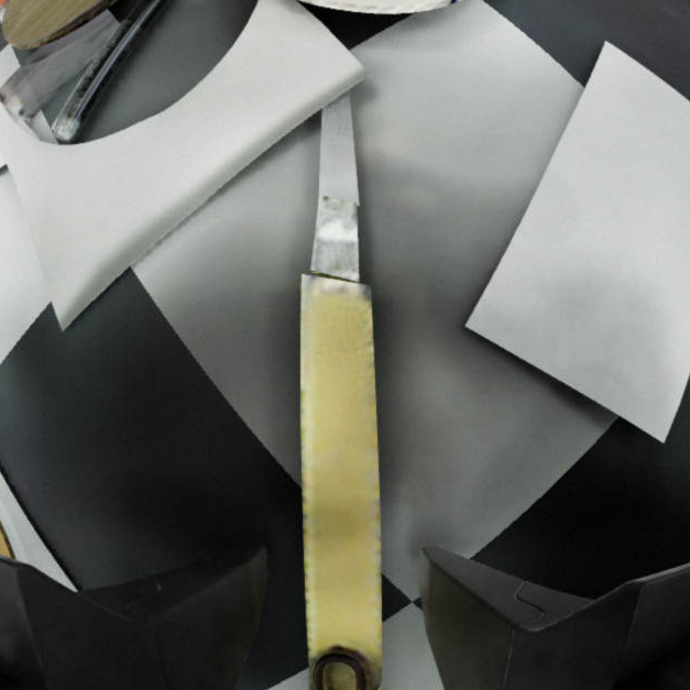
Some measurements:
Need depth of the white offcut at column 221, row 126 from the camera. Approx. 10.3 centimeters.
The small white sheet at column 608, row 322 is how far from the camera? Approx. 9.7 centimeters.
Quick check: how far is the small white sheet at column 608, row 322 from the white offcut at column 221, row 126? Approx. 11.5 centimeters.
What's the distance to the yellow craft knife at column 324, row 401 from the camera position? Approx. 9.1 centimeters.
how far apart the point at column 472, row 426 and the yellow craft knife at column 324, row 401 Approx. 3.8 centimeters.
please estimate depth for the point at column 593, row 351 Approx. 9.7 centimeters.
